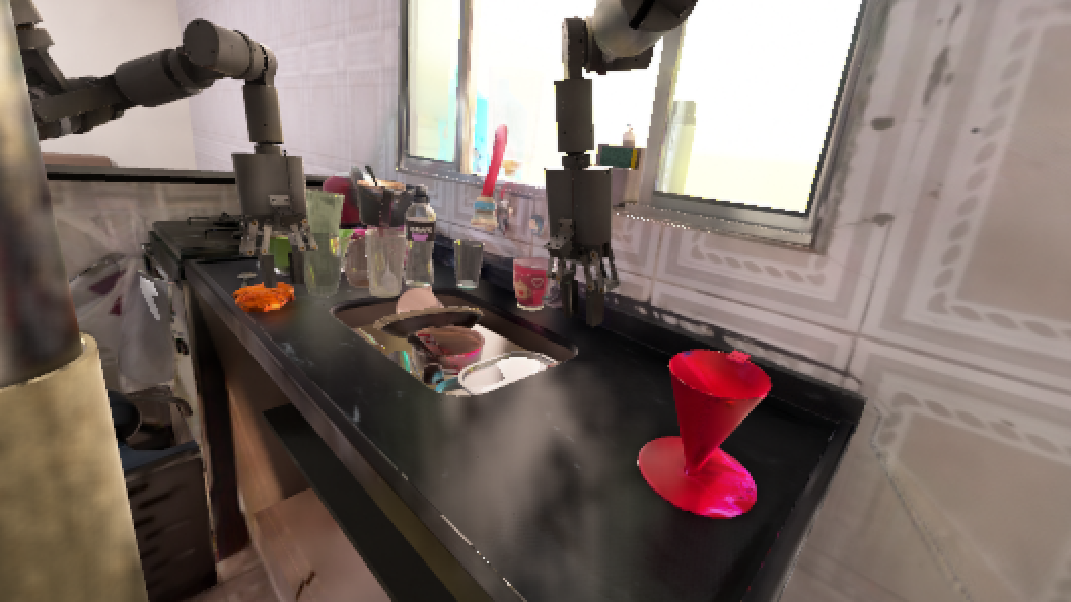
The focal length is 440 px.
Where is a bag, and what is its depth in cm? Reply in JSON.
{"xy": [106, 274], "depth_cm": 122.0}
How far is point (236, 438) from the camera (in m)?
1.18
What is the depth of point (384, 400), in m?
0.58
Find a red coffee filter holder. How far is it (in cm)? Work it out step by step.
Position in the image: (710, 483)
Edge pixels: (693, 512), (714, 350)
Apparent size = sqrt((714 - 693)**2 + (512 - 350)**2) = 163 px
Actual size ~ 17.6 cm
Depth = focal length * actual size / apparent size = 440 * 17.6 / 163 = 47.5 cm
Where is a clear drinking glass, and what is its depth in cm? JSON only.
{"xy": [394, 254], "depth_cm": 91.5}
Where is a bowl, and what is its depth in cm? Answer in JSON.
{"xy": [467, 343], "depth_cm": 84.1}
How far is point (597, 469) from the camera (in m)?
0.49
